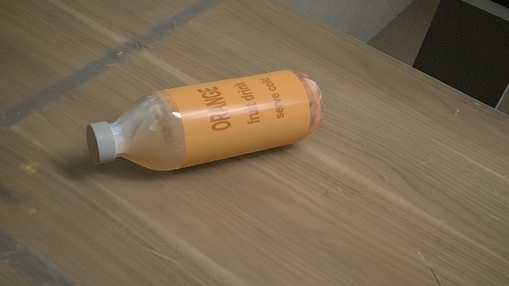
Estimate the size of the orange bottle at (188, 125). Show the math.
Real size ~ 18.8 cm
Edges: (114, 140), (321, 99)
Apparent size = sqrt((321 - 114)**2 + (140 - 99)**2) = 211 px
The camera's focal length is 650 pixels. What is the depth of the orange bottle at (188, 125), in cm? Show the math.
Depth = focal length * real size / apparent size = 650 * 18.8 / 211 = 57.9 cm
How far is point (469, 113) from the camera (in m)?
0.725
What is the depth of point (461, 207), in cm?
60.8
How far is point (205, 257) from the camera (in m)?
0.510
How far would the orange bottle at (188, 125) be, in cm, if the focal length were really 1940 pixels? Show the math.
Depth = focal length * real size / apparent size = 1940 * 18.8 / 211 = 172.9 cm
